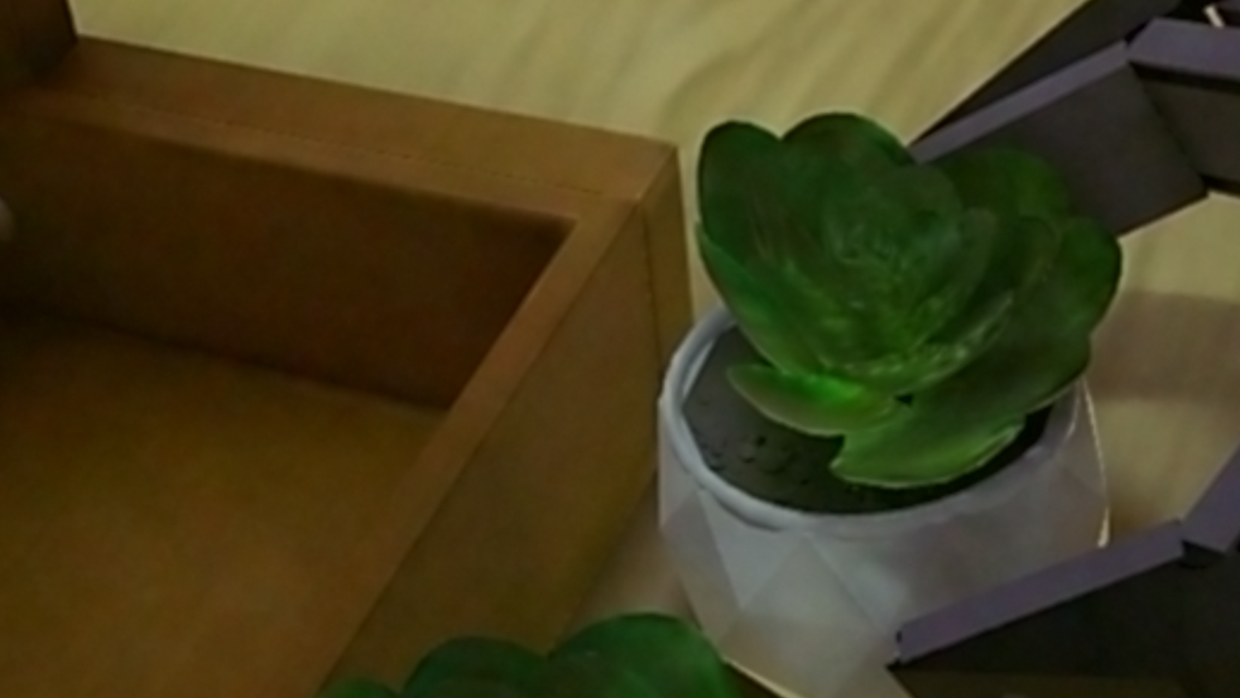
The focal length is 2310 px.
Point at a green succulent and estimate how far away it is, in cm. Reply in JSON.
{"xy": [876, 279], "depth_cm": 29.4}
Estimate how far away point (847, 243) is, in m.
0.300
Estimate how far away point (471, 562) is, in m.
0.312
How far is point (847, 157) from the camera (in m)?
0.312
